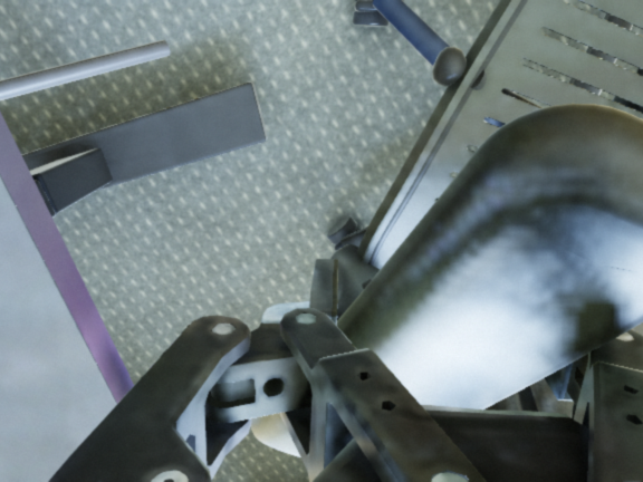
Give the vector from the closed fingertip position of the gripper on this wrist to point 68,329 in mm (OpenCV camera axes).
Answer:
(-131, 19, 35)

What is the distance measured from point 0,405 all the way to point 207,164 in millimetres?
734

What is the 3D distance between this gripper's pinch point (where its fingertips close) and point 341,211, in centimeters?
77.5

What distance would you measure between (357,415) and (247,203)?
2.874 feet

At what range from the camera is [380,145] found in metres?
0.90

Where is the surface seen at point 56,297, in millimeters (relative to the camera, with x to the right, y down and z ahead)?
(-100, 21, 202)

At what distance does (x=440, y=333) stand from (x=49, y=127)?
3.137 ft

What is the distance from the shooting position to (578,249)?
0.09 metres

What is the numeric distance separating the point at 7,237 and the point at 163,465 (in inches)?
5.91

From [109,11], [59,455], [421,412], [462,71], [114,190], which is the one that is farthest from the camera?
[114,190]

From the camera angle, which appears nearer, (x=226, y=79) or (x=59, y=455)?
(x=59, y=455)

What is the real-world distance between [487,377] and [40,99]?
3.146 ft

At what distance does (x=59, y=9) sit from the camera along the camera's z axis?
2.772 feet

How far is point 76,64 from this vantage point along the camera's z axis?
496 mm

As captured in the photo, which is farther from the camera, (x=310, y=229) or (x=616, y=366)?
(x=310, y=229)

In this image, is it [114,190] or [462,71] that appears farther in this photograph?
[114,190]

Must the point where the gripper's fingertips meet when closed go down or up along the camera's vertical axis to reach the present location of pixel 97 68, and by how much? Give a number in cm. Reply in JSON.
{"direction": "up", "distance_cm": 17.8}

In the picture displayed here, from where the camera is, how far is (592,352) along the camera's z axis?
11.4 cm

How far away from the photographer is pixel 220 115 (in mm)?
813

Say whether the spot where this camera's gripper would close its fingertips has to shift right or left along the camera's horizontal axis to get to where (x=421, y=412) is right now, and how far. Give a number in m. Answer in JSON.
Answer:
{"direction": "left", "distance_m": 0.018}

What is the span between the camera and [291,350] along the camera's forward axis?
115 mm

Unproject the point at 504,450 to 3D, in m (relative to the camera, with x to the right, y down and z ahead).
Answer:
(0.030, 0.035, 0.088)

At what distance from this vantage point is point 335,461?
8.9cm

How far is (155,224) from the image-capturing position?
0.97 metres

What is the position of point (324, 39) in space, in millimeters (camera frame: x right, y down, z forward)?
(5, -321, 845)

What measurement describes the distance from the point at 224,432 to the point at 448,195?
71 mm

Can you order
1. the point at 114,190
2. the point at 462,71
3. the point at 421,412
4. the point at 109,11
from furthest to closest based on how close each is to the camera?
the point at 114,190 → the point at 109,11 → the point at 462,71 → the point at 421,412
